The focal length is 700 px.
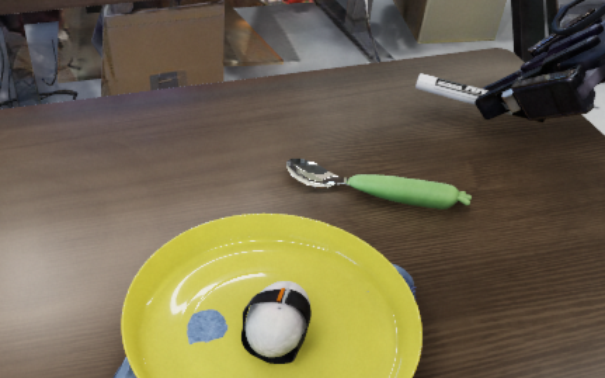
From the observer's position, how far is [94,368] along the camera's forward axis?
0.431 m

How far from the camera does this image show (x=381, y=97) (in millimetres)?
710

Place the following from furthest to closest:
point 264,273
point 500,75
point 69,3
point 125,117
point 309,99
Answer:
1. point 500,75
2. point 309,99
3. point 125,117
4. point 69,3
5. point 264,273

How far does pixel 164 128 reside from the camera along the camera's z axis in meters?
0.643

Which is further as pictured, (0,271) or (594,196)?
(594,196)

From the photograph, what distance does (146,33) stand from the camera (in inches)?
67.66

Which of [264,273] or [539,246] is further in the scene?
[539,246]

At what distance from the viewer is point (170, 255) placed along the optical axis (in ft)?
1.526

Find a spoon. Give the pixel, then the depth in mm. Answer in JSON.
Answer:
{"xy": [375, 186], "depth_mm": 577}

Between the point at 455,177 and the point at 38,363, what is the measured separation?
37.5 centimetres

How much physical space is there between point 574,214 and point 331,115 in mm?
230

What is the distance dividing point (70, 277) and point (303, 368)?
19.1 centimetres

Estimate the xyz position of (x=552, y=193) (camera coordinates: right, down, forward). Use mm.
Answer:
(208, 5, 612)

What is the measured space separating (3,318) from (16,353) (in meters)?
0.034

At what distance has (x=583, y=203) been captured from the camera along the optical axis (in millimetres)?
605

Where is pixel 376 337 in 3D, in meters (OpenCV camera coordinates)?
(0.046, 0.094, 0.438)

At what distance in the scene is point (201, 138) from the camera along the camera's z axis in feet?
2.084

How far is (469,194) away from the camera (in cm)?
60.2
